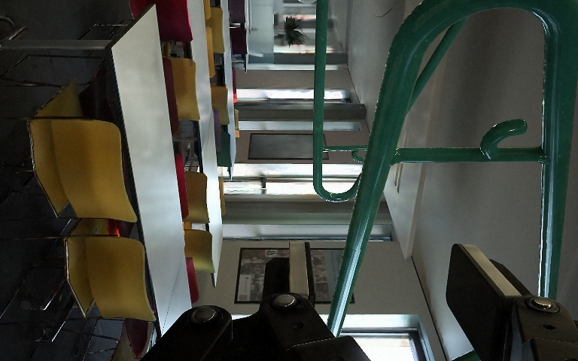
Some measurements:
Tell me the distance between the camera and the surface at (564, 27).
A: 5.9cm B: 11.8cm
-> B: 11.8cm
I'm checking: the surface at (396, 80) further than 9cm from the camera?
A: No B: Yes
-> B: Yes
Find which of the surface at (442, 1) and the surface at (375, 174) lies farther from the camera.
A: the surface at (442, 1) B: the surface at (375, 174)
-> B: the surface at (375, 174)
